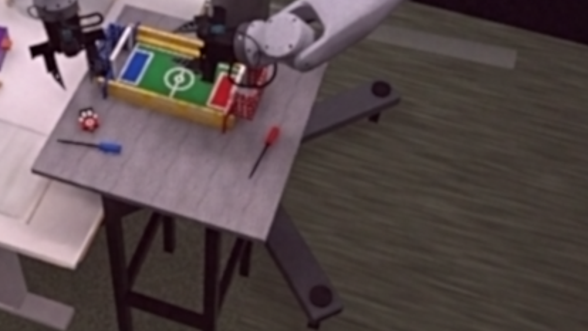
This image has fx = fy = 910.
The camera depth at the table near (222, 192) is 5.4 feet.
Looking at the spot at pixel (320, 129) and the spot at pixel (101, 110), the camera sits closer to the spot at pixel (101, 110).
The range from the camera to the spot at pixel (230, 9) is 6.5 feet.
The range from the camera to the spot at pixel (189, 158) is 5.5 feet.
